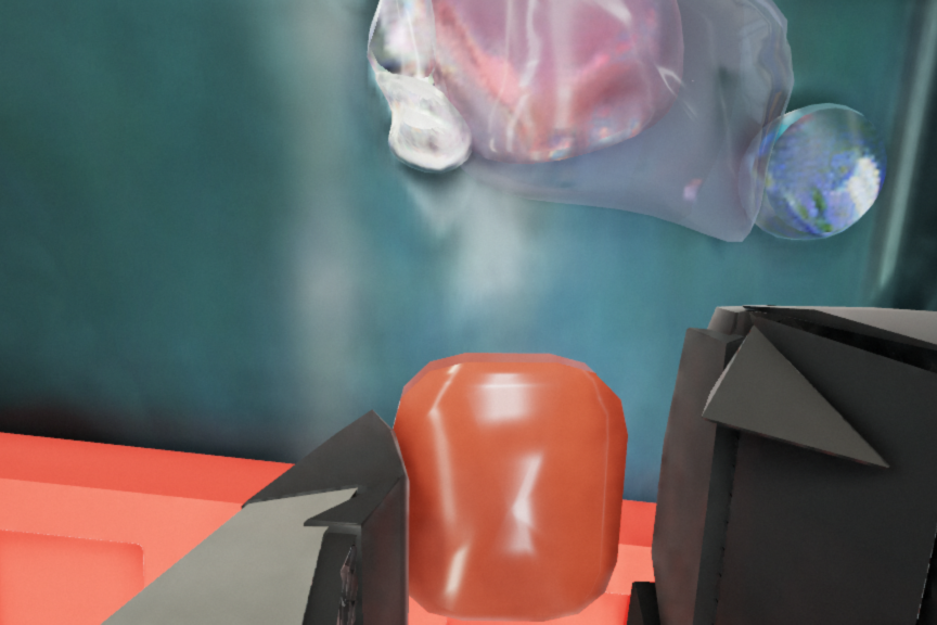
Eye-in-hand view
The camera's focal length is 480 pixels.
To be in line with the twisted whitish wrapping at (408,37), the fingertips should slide 17 millimetres left.
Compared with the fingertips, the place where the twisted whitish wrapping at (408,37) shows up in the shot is higher.
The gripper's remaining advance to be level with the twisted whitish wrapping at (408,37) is 57 millimetres.
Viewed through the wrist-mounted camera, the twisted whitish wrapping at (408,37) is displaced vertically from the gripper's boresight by 81 millimetres up.
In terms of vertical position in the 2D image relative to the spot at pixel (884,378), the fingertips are further down.
